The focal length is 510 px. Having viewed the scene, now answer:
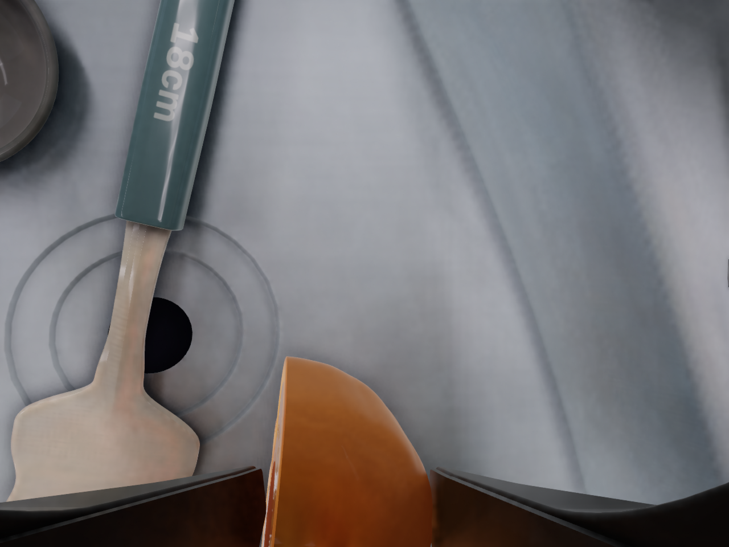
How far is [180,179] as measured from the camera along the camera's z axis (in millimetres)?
104

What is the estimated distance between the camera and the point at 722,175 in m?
0.071

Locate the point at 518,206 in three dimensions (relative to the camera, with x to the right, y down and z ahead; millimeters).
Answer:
(34, -15, 114)

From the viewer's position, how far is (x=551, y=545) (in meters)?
0.040

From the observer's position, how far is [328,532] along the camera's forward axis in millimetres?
74

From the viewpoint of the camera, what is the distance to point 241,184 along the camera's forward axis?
4.70 inches

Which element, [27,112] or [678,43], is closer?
[678,43]

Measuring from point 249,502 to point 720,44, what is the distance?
0.099 m

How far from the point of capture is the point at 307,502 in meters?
0.075

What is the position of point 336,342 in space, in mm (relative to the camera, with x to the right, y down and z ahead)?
(-7, 17, 128)

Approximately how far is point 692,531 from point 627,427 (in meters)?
0.094

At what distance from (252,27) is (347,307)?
6.8cm

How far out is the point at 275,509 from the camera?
0.074m

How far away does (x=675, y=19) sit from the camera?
67 millimetres

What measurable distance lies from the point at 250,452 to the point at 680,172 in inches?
4.26

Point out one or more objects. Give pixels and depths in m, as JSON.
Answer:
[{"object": "beige spatula", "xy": [77, 431], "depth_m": 0.116}]

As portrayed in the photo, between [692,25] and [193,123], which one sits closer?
[692,25]

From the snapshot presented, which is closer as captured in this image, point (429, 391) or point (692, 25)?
point (692, 25)
